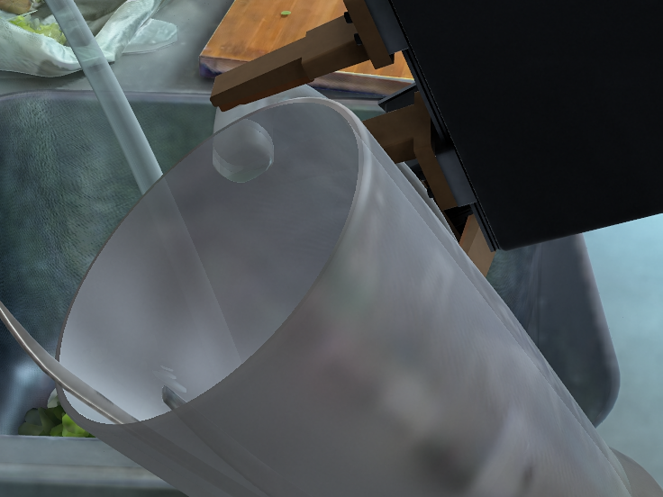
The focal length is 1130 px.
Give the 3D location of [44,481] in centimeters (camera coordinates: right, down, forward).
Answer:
(-16.0, 13.0, 63.0)

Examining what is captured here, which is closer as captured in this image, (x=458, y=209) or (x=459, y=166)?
(x=459, y=166)

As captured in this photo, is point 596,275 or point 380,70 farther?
point 380,70

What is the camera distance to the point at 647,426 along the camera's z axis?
0.666 m

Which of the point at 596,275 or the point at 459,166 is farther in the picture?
the point at 596,275

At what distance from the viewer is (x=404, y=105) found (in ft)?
1.603

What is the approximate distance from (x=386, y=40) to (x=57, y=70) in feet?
2.236

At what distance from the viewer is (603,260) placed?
0.794 m

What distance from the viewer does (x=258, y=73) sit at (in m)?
0.370

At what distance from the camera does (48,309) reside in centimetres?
109.9

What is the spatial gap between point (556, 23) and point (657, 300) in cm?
46.6

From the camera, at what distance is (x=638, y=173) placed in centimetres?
36.4

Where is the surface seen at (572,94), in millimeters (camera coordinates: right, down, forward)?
(74, -48, 347)

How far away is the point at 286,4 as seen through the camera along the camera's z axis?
3.529 ft

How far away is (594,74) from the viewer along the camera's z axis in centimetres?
34.2

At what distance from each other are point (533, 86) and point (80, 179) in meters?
0.735

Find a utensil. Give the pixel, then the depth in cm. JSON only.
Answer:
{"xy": [101, 402], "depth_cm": 33.9}

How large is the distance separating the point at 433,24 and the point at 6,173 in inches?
29.09
